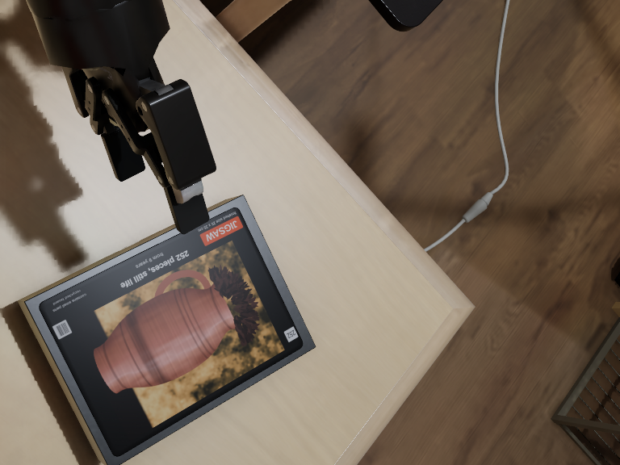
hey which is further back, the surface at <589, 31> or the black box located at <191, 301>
The surface at <589, 31> is more distant.

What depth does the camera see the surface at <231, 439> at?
About 0.74 metres.

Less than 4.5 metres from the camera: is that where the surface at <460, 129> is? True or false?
True.

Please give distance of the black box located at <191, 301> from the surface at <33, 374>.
I'd say 0.14 metres.

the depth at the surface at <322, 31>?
Roughly 1.68 metres from the viewpoint.

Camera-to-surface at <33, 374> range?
Around 0.67 metres.

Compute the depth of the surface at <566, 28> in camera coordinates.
The surface at <566, 28> sits about 1.95 metres away.

